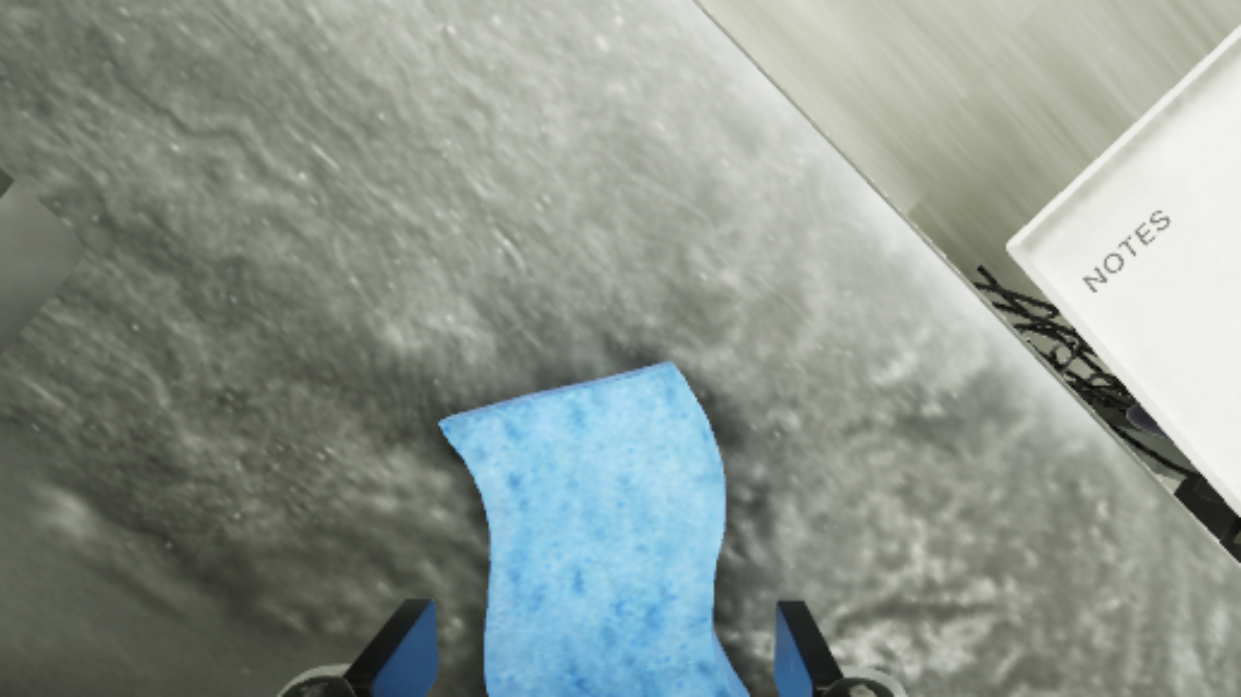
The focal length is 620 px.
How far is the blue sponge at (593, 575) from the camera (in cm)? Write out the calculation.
Physical span ≈ 6.7 cm
Endpoints: (489, 594), (718, 553)
Span in pixels = √((718 - 489)² + (594 - 553)²) = 233 px
Distance from the camera = focal length · physical span / span in pixels = 620 · 6.7 / 233 = 17.8 cm
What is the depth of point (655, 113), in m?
0.185
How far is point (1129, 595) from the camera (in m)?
0.207
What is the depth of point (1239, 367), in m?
0.311
